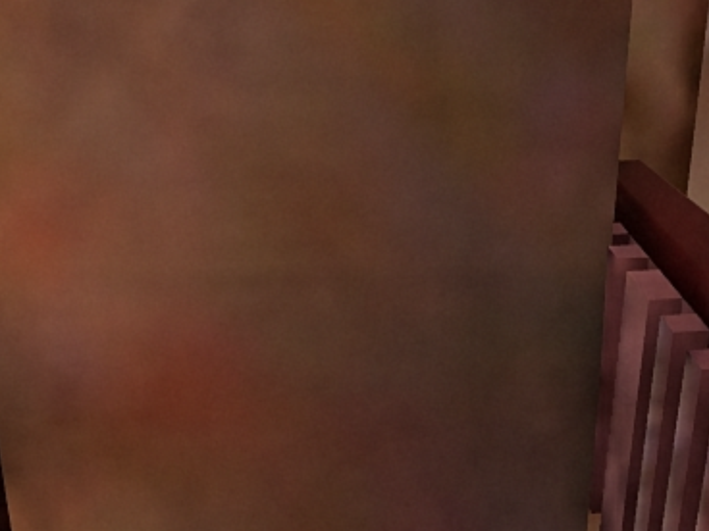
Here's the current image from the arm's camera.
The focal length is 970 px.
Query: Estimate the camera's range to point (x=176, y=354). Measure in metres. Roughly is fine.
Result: 0.06 m
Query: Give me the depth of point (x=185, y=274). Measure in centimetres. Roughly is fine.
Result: 6 cm
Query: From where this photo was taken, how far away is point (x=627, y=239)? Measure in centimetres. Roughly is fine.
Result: 6 cm
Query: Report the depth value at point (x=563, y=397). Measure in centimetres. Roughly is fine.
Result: 7 cm
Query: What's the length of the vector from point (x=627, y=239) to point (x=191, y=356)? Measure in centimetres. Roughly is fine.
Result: 3 cm
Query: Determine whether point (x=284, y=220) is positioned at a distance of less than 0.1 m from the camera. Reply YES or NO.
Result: YES
